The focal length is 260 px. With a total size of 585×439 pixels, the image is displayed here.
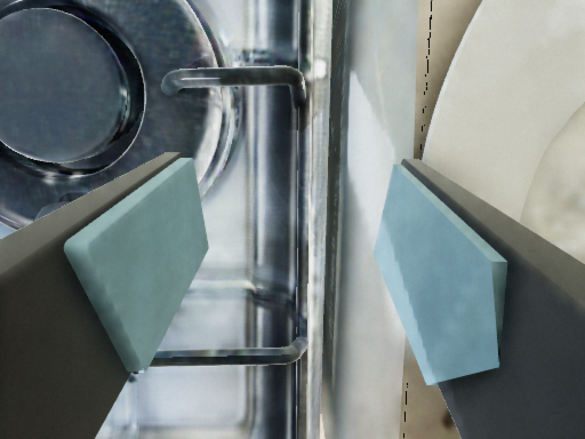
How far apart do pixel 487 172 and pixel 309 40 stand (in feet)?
0.333

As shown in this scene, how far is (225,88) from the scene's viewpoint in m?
0.134

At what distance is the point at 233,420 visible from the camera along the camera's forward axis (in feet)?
0.549

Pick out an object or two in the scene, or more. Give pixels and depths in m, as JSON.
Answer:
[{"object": "burner cap", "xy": [69, 62], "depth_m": 0.114}, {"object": "grate", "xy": [174, 78], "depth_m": 0.107}]

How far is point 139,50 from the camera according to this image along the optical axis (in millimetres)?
119

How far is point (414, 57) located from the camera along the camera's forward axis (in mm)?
81

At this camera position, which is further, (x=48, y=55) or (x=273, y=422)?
(x=273, y=422)

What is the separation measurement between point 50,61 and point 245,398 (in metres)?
0.207

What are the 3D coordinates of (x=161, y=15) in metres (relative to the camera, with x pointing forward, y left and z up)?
(0.120, 0.061, 0.095)

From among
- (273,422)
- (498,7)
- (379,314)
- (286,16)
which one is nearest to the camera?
(498,7)

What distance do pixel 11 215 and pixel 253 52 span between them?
5.90 inches

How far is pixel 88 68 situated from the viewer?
0.375ft

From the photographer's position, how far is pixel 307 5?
122mm

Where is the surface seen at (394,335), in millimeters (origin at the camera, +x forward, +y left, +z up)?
(96, -38, -43)

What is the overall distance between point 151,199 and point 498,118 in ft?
0.279

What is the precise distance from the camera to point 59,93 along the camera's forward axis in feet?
0.377

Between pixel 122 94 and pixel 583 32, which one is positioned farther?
pixel 122 94

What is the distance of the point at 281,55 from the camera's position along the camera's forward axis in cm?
13.8
